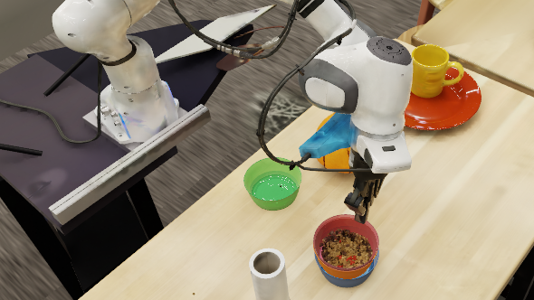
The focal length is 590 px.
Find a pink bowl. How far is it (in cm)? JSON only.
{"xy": [341, 219], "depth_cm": 110.4}
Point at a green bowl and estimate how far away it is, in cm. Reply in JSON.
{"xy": [267, 173], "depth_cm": 126.5}
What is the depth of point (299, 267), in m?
1.12
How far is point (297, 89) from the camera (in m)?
2.91
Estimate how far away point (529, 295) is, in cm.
199.3
